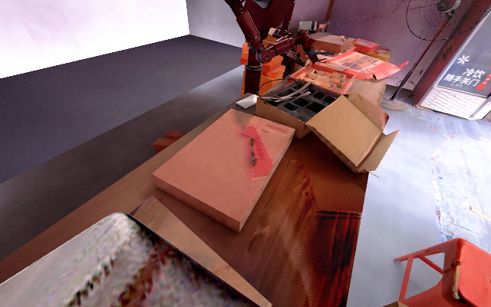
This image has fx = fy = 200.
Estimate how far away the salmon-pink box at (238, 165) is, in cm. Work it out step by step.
Actual size ≈ 31.2 cm
Edges: (193, 139), (268, 182)
Size in pixels = √((268 - 193)² + (182 - 139)²) = 86 px
Distance from the camera = focal length × actual size / size in pixels = 200 × 31.2 / 86 = 72.6 cm
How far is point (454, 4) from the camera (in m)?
1.925
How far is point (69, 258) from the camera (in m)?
0.262
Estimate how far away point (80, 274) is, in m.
0.250
